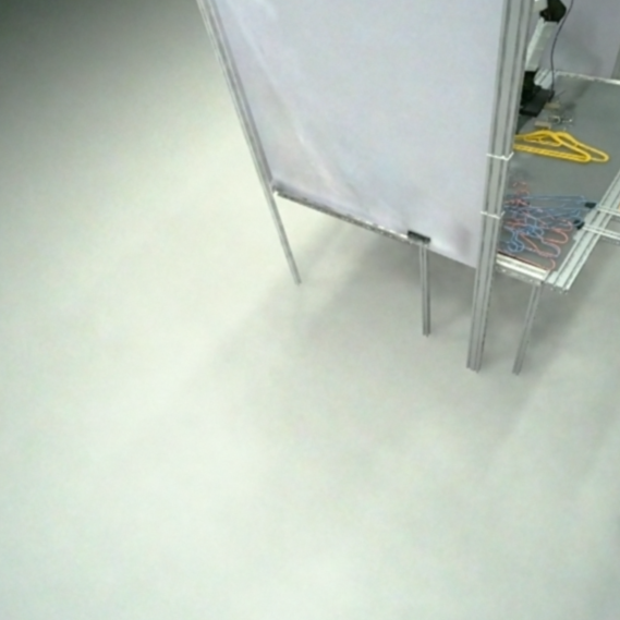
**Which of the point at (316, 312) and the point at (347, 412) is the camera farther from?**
The point at (316, 312) is the farther one.

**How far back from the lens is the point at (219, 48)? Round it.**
About 1.8 m.

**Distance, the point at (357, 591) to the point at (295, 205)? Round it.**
2.3 m

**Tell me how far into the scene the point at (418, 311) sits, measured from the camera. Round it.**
2.6 m from the camera.

